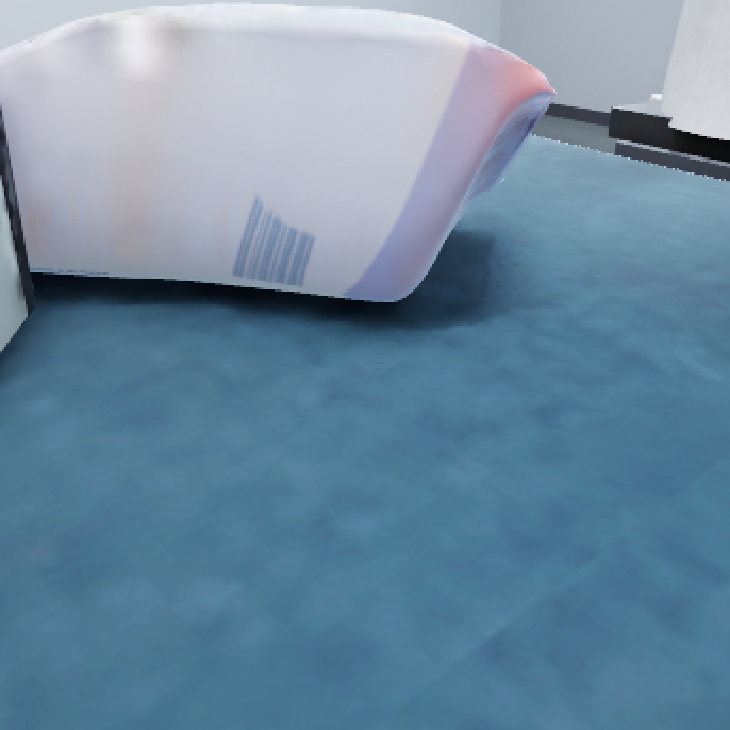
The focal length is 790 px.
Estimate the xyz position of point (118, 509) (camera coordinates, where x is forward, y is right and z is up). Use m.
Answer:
(0.169, -0.051, -0.030)

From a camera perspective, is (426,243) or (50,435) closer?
(50,435)

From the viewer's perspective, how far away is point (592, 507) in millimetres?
168

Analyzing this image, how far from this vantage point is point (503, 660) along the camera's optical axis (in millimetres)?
133

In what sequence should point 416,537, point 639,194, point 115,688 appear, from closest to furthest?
point 115,688 < point 416,537 < point 639,194

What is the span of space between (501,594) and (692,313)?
0.15 m

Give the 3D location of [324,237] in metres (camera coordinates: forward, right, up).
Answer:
(0.232, -0.012, 0.038)

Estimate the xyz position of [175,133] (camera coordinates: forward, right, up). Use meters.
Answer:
(0.228, -0.054, 0.067)

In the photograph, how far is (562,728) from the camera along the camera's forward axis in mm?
121

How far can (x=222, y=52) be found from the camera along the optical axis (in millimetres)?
216

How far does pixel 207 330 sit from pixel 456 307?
0.266ft

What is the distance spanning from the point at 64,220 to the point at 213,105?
6.2cm

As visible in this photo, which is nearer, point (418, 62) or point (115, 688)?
point (115, 688)

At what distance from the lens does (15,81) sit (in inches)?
9.00

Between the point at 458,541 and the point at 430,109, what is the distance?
0.11 metres

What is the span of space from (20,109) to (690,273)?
236 mm

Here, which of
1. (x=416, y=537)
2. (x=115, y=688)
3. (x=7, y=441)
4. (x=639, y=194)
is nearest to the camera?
(x=115, y=688)

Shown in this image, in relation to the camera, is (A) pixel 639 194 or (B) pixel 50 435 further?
(A) pixel 639 194

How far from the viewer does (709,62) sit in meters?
0.47

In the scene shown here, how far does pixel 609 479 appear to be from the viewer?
0.580 ft

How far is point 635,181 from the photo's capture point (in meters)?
0.42

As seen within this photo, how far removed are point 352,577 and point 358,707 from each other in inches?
1.12

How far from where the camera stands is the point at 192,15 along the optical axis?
0.21m
